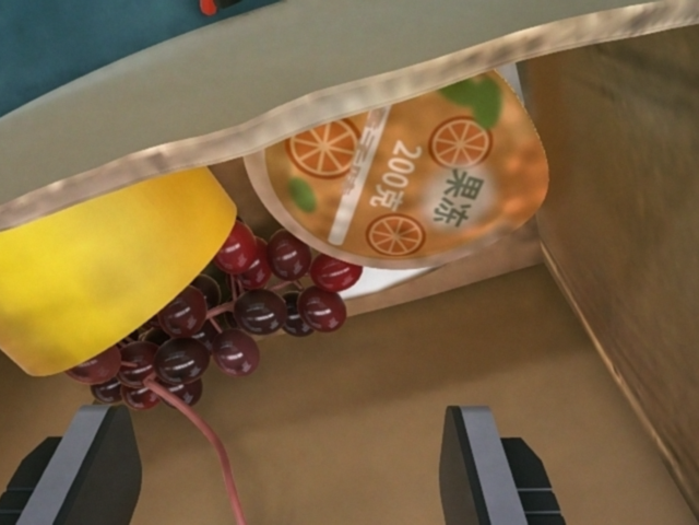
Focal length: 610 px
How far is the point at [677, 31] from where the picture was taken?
0.107 metres
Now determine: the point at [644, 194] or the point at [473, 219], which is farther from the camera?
the point at [473, 219]
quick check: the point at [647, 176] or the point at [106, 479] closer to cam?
the point at [106, 479]
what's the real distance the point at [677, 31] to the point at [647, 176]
0.041 metres
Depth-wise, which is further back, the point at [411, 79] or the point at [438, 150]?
the point at [438, 150]
